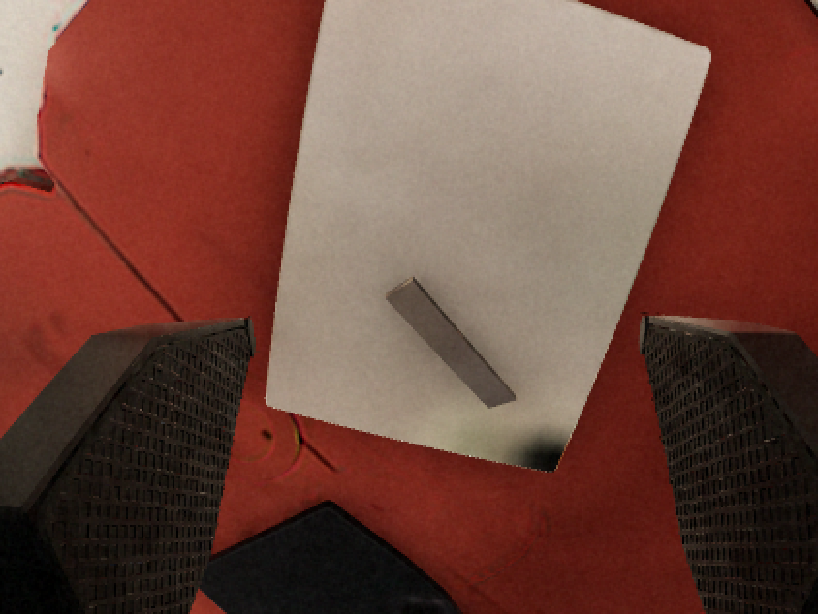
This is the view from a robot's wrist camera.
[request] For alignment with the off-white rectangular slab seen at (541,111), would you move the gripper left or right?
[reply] Right.
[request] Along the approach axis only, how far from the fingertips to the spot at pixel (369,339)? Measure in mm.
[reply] Approximately 29 mm.
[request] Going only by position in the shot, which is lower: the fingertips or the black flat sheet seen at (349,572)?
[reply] In the shot, the black flat sheet seen at (349,572) appears lower than the fingertips.
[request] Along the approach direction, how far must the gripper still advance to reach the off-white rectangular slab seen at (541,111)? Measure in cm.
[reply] Around 2.9 cm to go.
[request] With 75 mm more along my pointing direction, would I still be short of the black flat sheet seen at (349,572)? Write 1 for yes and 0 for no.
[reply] 0
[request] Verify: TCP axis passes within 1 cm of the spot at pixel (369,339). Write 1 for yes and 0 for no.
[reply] 0
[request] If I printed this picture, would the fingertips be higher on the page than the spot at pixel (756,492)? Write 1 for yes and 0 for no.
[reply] 1.
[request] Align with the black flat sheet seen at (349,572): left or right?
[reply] My answer: left.
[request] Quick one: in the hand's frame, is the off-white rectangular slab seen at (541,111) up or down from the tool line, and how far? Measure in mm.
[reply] Shift 25 mm up.
